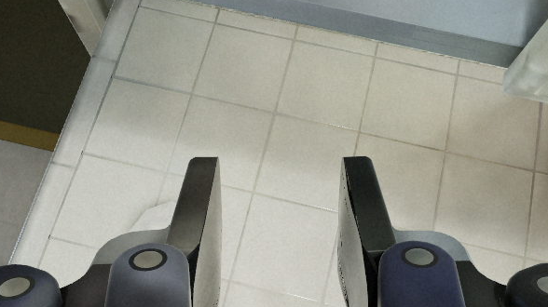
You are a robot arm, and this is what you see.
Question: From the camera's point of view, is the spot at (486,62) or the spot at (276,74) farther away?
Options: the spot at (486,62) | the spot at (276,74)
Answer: the spot at (276,74)

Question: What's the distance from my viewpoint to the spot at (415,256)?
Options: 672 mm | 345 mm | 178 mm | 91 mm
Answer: 91 mm

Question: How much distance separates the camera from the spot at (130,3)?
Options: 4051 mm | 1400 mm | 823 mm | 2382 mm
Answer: 823 mm

